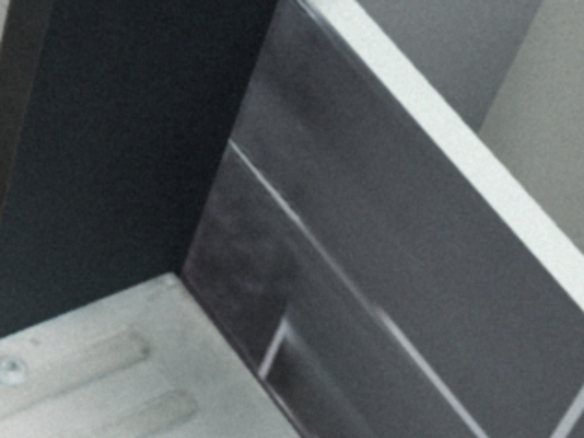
The surface at (x=477, y=51) and the surface at (x=490, y=353): which is further from the camera?
surface at (x=477, y=51)

I want to know how far the surface at (x=360, y=425) is from the camera. (Unit: inches)
16.4

Which is the far one, the surface at (x=442, y=355) or the surface at (x=228, y=340)?
surface at (x=228, y=340)

Where along the depth axis is the surface at (x=203, y=104), counting from the camera? (Unit: inches)
15.9

Please report the distance between the lens and the surface at (x=575, y=334). (Unit: inches)
13.9

